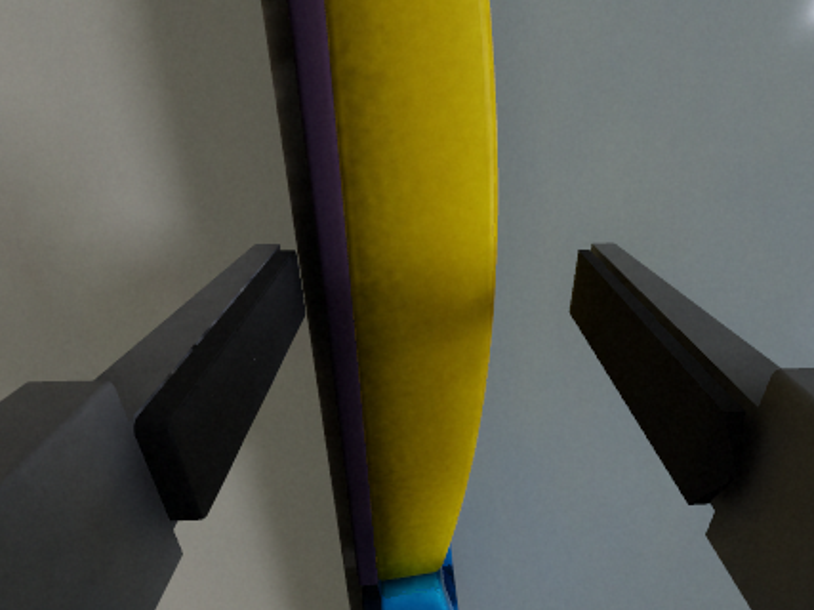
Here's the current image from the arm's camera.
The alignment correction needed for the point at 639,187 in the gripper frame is 60 millimeters right and 3 millimeters up.
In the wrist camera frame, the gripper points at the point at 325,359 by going down.
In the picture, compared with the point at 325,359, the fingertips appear higher.
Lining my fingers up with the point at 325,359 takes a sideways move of 24 millimeters left.
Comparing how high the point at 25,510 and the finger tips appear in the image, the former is lower.
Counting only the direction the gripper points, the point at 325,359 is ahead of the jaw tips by 6 millimeters.
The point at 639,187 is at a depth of 135 millimeters.
